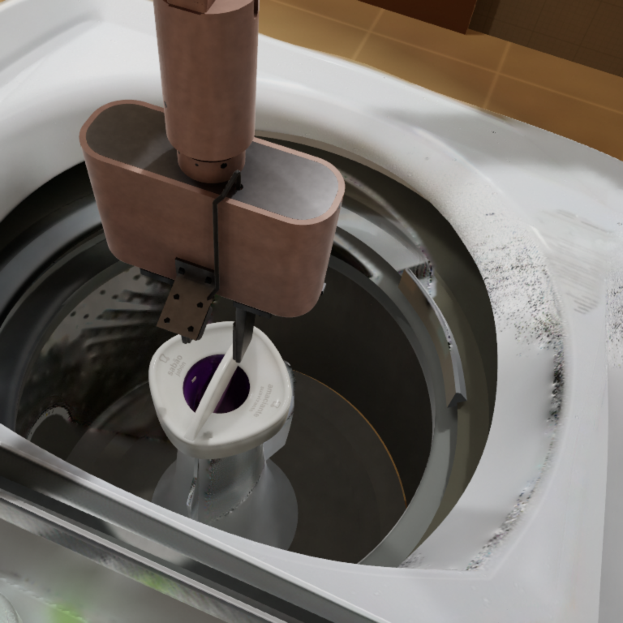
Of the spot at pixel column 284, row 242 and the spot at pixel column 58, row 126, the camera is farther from the spot at pixel column 58, row 126.
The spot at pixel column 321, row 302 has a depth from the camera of 0.895 metres.
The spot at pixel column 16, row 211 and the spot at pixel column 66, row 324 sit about 0.190 metres from each other.
